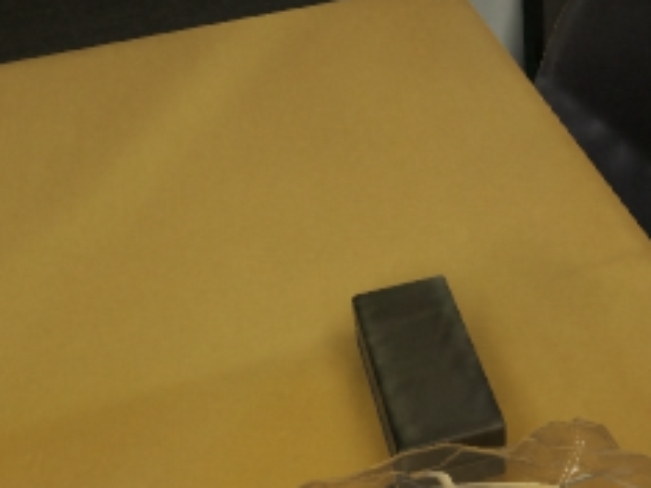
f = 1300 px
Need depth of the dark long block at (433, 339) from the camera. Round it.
64 centimeters.
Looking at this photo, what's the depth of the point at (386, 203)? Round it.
81 centimeters.
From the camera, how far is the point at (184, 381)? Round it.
68 centimeters.
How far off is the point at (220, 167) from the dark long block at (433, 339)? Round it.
28 centimeters.
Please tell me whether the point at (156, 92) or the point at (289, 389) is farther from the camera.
The point at (156, 92).
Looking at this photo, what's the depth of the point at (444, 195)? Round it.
81 centimeters.
